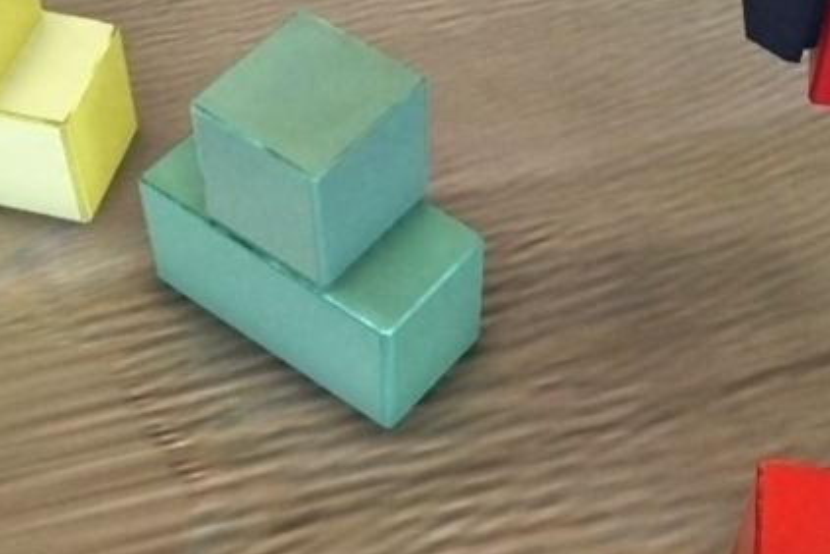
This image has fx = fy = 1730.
The green block seen at (322, 189) is roughly 4.3cm across.
The depth of the long green block seen at (407, 301) is 30.1cm.
Along the camera's viewing axis, the long yellow block seen at (79, 71) is 33.7cm out.
